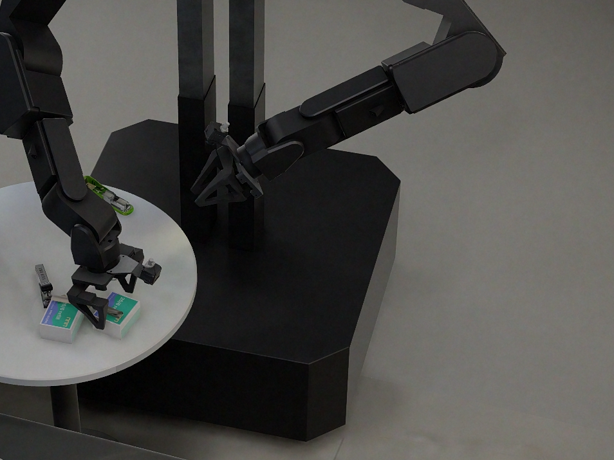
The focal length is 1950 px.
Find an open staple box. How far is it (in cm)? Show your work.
Pixel: (62, 320)
Edge pixels: (44, 312), (79, 328)
Size in pixels = sqrt((79 - 44)^2 + (328 - 312)^2) = 38 px
Real size ≈ 6.2 cm
Depth = focal length * real size / size in pixels = 1950 * 6.2 / 38 = 318.2 cm
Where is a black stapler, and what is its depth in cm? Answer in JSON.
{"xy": [47, 289], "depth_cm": 322.1}
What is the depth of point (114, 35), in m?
4.689
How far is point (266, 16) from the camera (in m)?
4.732
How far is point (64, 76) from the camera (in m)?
4.575
